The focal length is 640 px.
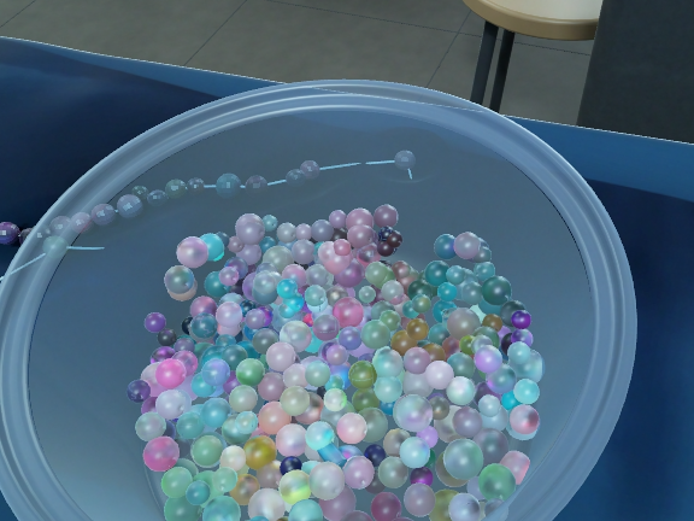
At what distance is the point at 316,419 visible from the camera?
18.2cm

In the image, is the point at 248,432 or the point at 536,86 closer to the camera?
the point at 248,432

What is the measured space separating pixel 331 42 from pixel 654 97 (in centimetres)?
123.9

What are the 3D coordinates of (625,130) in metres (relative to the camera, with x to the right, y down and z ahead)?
(0.224, -0.104, 0.503)

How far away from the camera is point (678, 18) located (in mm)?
420

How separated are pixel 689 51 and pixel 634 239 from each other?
0.295 metres

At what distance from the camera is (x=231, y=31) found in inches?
66.13

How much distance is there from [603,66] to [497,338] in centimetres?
36.8

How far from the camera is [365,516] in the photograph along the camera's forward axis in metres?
0.161

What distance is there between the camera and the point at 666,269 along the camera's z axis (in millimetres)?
205

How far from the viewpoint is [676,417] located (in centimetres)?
17.7

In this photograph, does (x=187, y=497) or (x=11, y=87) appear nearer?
(x=187, y=497)

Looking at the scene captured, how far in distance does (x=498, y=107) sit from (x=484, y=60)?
12.66 inches

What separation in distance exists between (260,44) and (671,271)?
5.130 feet

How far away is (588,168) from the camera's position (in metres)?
0.239

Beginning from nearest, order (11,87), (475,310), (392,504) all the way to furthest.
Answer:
(392,504), (475,310), (11,87)

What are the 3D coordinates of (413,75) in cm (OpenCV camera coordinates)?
(15.7, -43.1, 149.0)

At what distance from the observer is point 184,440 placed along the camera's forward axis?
185 mm

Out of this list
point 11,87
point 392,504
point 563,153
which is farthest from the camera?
point 11,87

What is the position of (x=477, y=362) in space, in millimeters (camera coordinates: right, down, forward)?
(35, 27, 170)

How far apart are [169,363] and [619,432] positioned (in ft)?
0.419

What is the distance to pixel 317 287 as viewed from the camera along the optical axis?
193 millimetres
